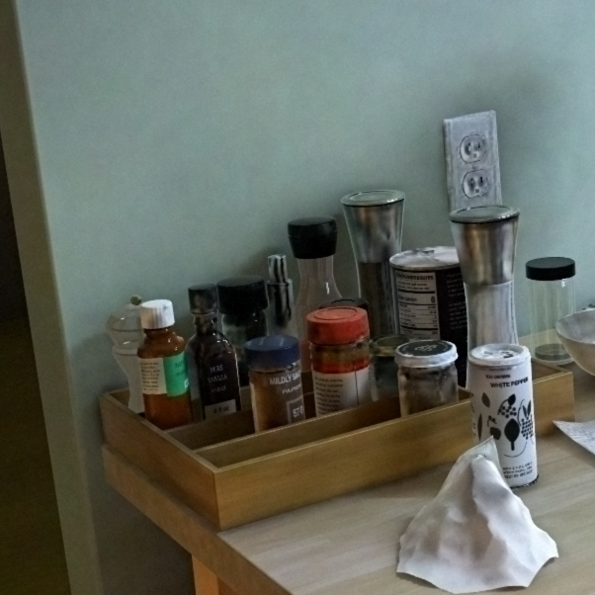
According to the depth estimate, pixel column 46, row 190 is 1.226 meters from the camera.
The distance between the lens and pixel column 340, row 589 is 0.945 meters.
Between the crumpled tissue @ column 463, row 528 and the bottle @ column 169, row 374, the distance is 0.331 meters.
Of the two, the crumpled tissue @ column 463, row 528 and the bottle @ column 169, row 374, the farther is the bottle.
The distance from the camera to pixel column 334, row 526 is 1.051 meters.
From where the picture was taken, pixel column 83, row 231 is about 1.250 meters away.
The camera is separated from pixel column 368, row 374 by 1.196 meters.
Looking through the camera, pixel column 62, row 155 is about 1.227 meters away.
